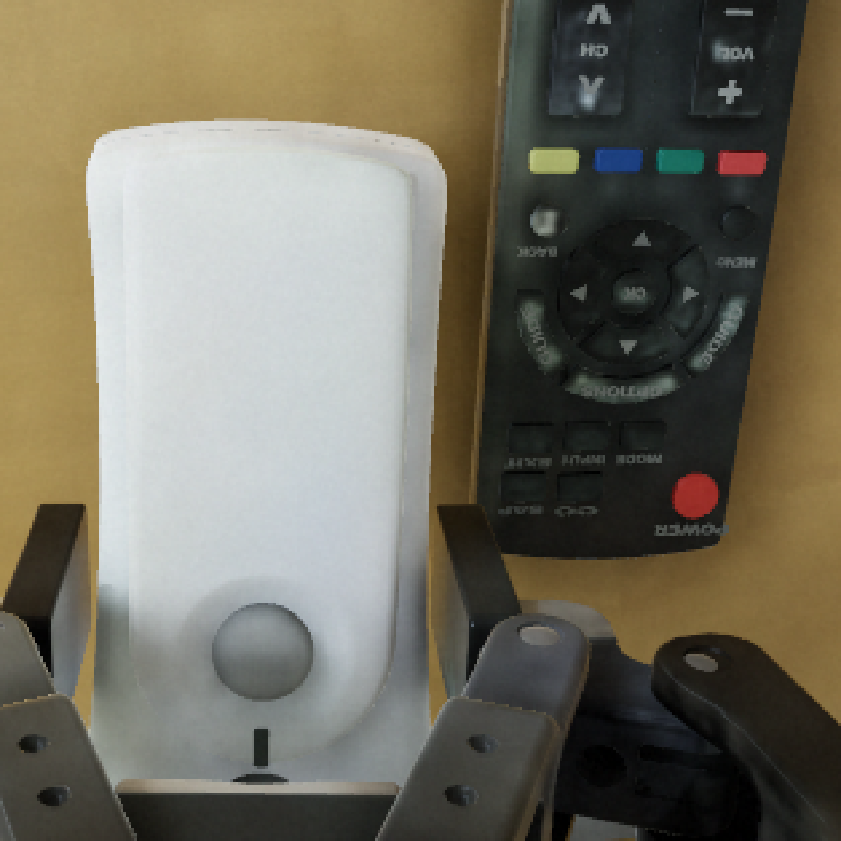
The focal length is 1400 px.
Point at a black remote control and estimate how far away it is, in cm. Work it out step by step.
Pixel: (641, 218)
Opposite edges: (490, 205), (773, 223)
Apparent span = sqrt((773 - 490)^2 + (223 - 205)^2) = 284 px
Real span: about 4.9 cm
Distance = focal length * real span / apparent span = 1400 * 4.9 / 284 = 24.2 cm
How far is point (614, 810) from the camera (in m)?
0.165
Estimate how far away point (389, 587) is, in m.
0.188
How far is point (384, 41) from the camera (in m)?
0.250
